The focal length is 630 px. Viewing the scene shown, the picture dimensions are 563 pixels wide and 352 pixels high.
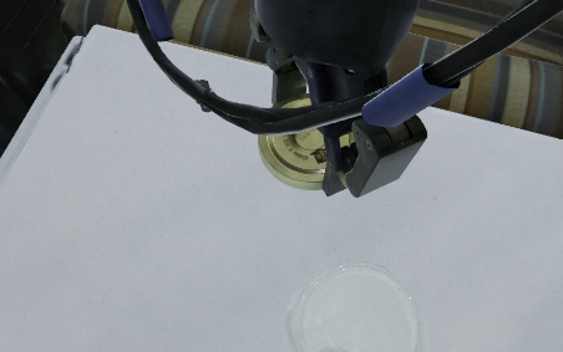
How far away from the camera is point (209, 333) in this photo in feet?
1.782

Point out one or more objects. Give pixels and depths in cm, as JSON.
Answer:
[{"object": "clear glass jar", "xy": [366, 335], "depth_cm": 37.4}]

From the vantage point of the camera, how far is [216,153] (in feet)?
2.043

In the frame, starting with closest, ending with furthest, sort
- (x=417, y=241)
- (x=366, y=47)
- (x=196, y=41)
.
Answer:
(x=366, y=47)
(x=417, y=241)
(x=196, y=41)

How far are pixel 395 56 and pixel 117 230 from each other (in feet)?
1.246

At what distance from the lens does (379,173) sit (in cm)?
30.0

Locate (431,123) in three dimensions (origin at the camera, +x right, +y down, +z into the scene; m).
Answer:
(0.156, -0.054, 0.643)

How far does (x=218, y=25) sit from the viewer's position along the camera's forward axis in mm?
758

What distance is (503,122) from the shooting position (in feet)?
2.360

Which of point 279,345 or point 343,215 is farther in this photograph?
point 343,215

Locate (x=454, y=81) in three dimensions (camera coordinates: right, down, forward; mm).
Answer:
(41, -22, 145)

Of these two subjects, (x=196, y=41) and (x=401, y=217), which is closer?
(x=401, y=217)

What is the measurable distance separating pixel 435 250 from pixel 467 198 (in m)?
0.066

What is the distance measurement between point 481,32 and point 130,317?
0.743m

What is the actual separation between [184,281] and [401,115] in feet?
1.434

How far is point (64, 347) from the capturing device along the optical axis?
21.18 inches

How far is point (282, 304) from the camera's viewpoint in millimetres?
555

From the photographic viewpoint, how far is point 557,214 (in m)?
0.597
